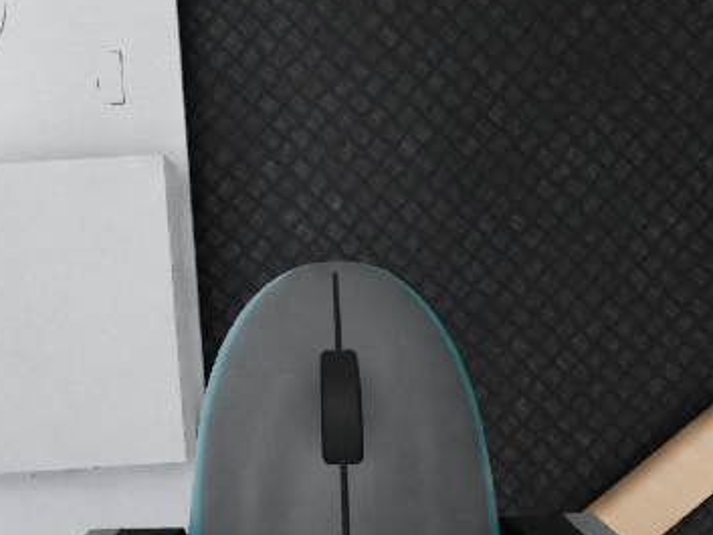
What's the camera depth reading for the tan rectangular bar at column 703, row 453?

7.2 inches

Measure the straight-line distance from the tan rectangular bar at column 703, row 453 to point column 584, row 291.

2.8 inches

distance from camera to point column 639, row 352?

7.7 inches

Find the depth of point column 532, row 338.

7.6 inches

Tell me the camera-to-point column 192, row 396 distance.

6.9 inches

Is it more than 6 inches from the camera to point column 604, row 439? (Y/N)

Y

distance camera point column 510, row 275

7.6 inches

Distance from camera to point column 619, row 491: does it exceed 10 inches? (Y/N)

N

